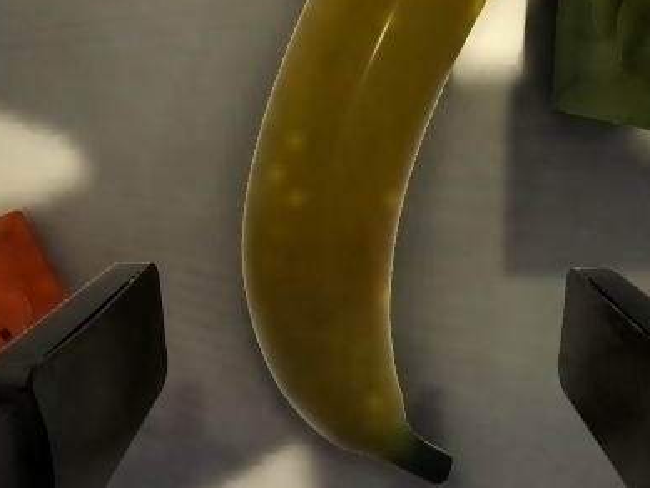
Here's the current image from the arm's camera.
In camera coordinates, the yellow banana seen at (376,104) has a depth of 111 millimetres.
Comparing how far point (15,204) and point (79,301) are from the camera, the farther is point (15,204).
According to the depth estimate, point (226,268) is 164 millimetres from the camera.
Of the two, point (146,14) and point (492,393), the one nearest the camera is point (146,14).
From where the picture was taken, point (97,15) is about 145 millimetres away.
